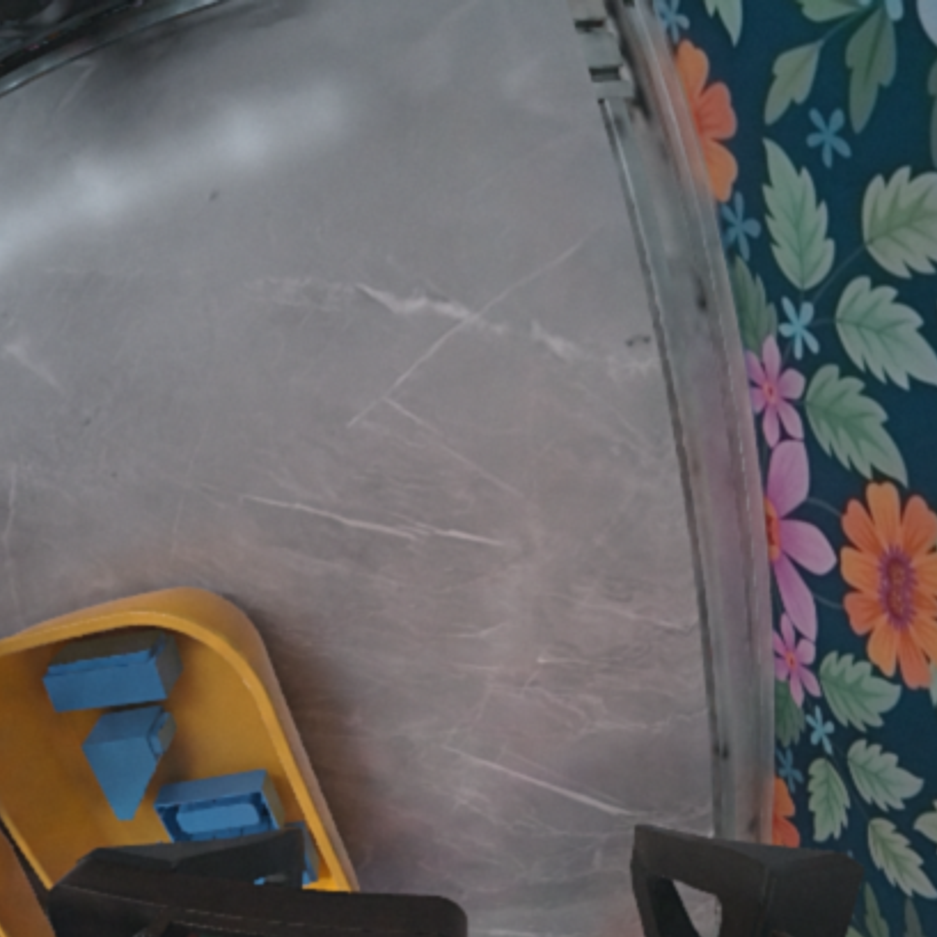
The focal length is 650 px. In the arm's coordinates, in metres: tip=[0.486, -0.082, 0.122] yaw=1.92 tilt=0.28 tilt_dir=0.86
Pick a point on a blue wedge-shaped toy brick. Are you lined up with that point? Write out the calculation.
Blue wedge-shaped toy brick: at (115, 752)
Where the gripper would land: (423, 631)
Gap right in the image ~ -0.157 m
Gap up in the image ~ -0.044 m
Image right, in the arm's axes = (cos(yaw), sin(yaw)) = (cos(1.92), sin(1.92)) = (-0.342, 0.940)
Image up, in the arm's axes = (-sin(yaw), cos(yaw)) = (-0.940, -0.342)
Move = gap right * image right + gap up * image up = -0.157 * (-0.342, 0.940) + (-0.044) * (-0.940, -0.342) = (0.095, -0.133) m
New position = tip + move = (0.486, -0.082) + (0.095, -0.133) = (0.581, -0.215) m
Distance to move = sqrt(0.095**2 + (-0.133)**2) = 0.163 m
Lined up (within 0.02 m)? 0.163 >= 0.02, so no
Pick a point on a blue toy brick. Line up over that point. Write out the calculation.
Blue toy brick: at (101, 663)
Where the gripper would land: (423, 631)
Gap right in the image ~ -0.154 m
Gap up in the image ~ 0.003 m
Image right, in the arm's axes = (cos(yaw), sin(yaw)) = (cos(1.92), sin(1.92)) = (-0.342, 0.940)
Image up, in the arm's axes = (-sin(yaw), cos(yaw)) = (-0.940, -0.342)
Move = gap right * image right + gap up * image up = -0.154 * (-0.342, 0.940) + 0.003 * (-0.940, -0.342) = (0.050, -0.146) m
New position = tip + move = (0.486, -0.082) + (0.050, -0.146) = (0.536, -0.228) m
Distance to move = sqrt(0.050**2 + (-0.146)**2) = 0.154 m
Lined up before moving (within 0.02 m)? 0.154 >= 0.02, so no
